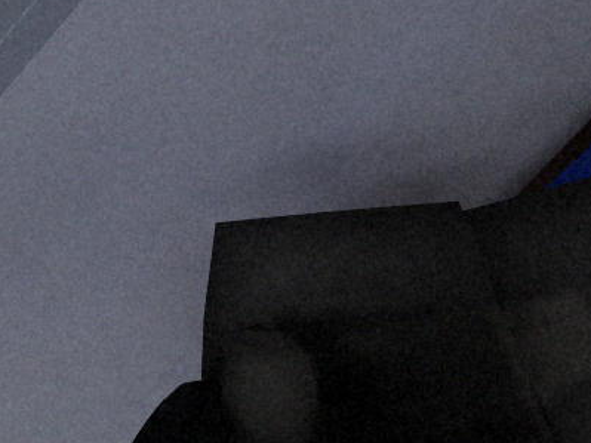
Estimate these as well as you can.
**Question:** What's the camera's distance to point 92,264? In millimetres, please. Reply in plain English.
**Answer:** Around 457 millimeters.

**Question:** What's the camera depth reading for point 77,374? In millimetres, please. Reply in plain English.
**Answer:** Roughly 495 millimeters.

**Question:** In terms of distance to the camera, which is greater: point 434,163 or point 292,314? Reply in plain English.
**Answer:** Point 434,163 is the more distant one.

